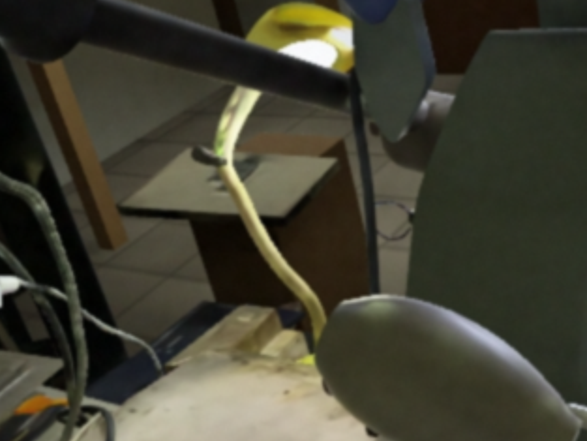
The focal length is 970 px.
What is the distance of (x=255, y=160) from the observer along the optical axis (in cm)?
155.5

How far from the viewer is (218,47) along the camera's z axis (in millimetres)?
337

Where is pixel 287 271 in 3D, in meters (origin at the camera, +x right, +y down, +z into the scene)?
(-0.005, 0.045, 0.866)

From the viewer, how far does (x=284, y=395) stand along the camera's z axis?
824mm

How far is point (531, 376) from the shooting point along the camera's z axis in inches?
9.69

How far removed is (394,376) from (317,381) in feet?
1.947

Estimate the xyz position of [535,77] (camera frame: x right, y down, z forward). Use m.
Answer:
(0.095, -0.056, 0.376)

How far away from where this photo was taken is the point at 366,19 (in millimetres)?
367

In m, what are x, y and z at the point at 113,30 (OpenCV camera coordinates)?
(-0.053, -0.056, 0.302)

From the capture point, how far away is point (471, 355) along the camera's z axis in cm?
24.4

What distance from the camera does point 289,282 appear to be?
2.852 ft

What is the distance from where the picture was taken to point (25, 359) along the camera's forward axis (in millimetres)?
1118

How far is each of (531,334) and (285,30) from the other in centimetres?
47.9

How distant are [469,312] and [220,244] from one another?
1231 mm

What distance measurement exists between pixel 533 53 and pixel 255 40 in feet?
1.395

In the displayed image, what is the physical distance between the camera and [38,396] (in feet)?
3.680
